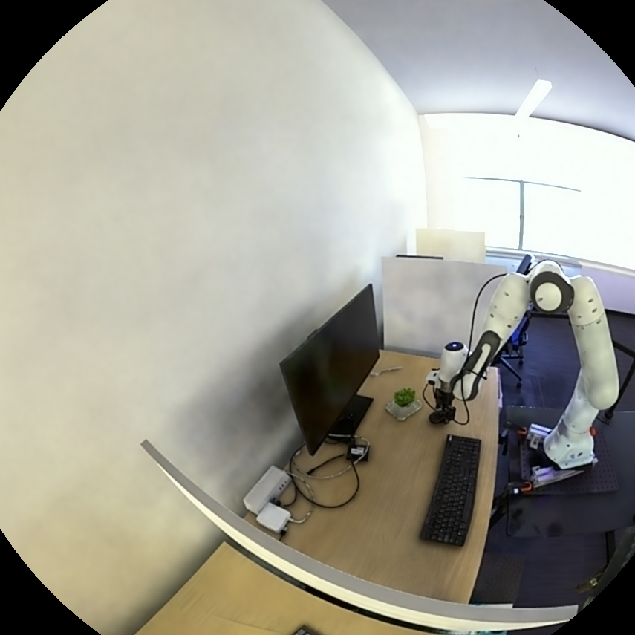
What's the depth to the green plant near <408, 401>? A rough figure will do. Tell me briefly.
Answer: 40 inches from the camera.
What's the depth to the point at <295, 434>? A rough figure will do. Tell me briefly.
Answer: 42 inches from the camera.
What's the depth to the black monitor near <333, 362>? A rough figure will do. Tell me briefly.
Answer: 34 inches from the camera.
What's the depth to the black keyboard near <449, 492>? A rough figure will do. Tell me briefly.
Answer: 26 inches from the camera.
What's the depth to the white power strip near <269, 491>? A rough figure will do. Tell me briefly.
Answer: 29 inches from the camera.
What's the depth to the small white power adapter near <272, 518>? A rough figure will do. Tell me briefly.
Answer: 26 inches from the camera.
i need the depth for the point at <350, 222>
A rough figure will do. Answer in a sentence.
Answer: Its depth is about 51 inches.
